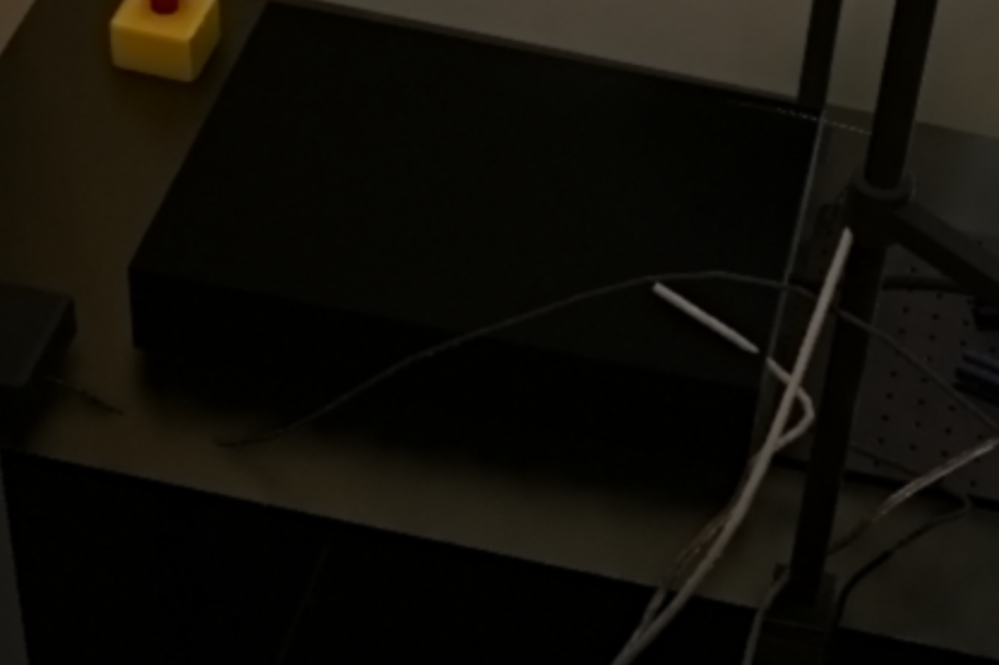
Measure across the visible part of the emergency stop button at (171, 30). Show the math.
Actual size ≈ 8.5 cm
Edge pixels: (122, 1), (211, 53)
Size in the image = √((211 - 122)² + (53 - 1)²) = 103 px
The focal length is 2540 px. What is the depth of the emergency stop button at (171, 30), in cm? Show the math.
Depth = focal length × actual size / size in the image = 2540 × 8.5 / 103 = 209.6 cm
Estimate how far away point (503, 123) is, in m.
2.09
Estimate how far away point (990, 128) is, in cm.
270.0
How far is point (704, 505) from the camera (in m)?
1.93
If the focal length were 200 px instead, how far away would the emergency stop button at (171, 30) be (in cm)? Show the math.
Depth = focal length × actual size / size in the image = 200 × 8.5 / 103 = 16.5 cm
